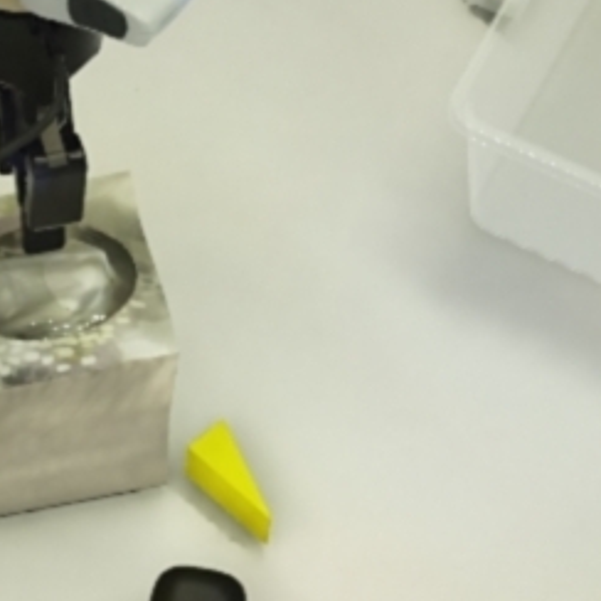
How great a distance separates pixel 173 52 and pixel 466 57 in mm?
161

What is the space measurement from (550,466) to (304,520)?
0.442 ft

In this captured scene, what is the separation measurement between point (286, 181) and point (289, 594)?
252 millimetres

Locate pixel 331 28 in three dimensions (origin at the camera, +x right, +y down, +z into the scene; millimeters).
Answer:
(17, -150, 2796)

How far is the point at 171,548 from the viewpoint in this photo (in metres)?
2.621

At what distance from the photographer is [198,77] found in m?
2.773

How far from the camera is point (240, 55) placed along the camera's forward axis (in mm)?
2783

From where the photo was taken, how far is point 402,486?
2650 mm

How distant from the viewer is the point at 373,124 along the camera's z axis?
2765mm

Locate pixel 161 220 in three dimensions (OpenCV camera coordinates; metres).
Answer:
(-0.075, -0.043, 2.724)

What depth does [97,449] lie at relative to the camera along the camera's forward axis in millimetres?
2583

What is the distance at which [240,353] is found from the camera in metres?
2.684

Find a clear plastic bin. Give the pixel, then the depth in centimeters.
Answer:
[587, 144], 276.6 centimeters

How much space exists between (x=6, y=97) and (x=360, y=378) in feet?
1.014

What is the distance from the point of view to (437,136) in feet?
9.069
